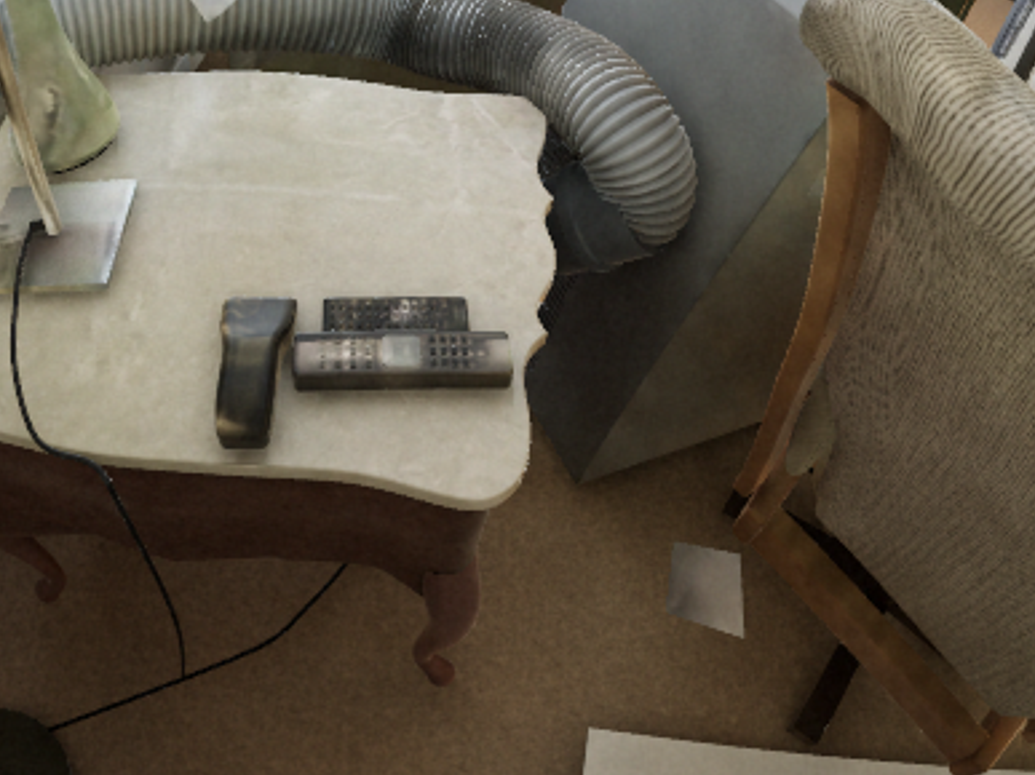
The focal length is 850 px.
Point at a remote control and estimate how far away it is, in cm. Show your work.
Position in the image: (461, 370)
Endpoints: (291, 362), (513, 362)
Apparent span = 513 - 291 = 222 px
Real span ≈ 18.7 cm
Depth = focal length · real span / apparent span = 850 · 18.7 / 222 = 71.6 cm
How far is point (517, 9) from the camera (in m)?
0.93
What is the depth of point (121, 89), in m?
0.89
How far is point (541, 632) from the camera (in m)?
1.23
